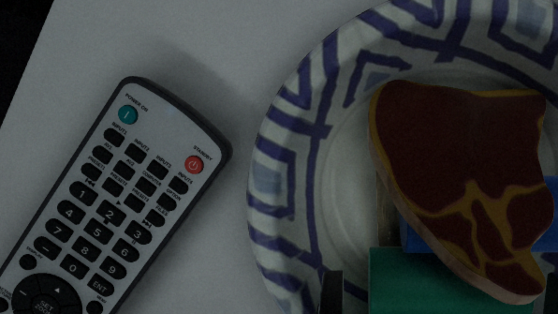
Suppose you drive the end effector forward by 1 cm. Would you still come up short of the remote control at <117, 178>? Write 1 for yes and 0 for no.
1

Looking at the image, how far left or right of the fingertips is the remote control?
12.3 cm left.

Is the pointing axis of your fingers within 3 cm of the point at <502, 80>? Write 1 for yes and 0 for no.
0

Give the depth of the point at <39, 124> relative to the camera.
About 20.5 cm.

How do I reposition the tool tip sideways and up or down so it's aimed at the point at <39, 124>?
16.6 cm left, 5.2 cm up.

End effector frame, image vertical: up or down toward the remote control?
Up.

sideways and vertical correction to aim the gripper at the point at <275, 32>?
6.2 cm left, 8.9 cm up.

